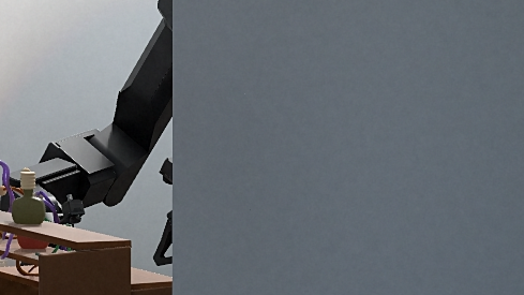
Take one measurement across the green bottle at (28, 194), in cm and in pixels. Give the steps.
True span ≈ 6.7 cm
Edge pixels: (28, 168), (28, 223)
Span in pixels = 223 - 168 = 55 px
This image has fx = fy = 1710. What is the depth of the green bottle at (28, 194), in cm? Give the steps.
Depth = focal length · true span / span in pixels = 1710 · 6.7 / 55 = 208.3 cm
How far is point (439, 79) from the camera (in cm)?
131.8
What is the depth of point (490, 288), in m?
1.304
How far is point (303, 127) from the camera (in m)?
1.450
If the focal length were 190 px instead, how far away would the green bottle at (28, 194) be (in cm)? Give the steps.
Depth = focal length · true span / span in pixels = 190 · 6.7 / 55 = 23.1 cm
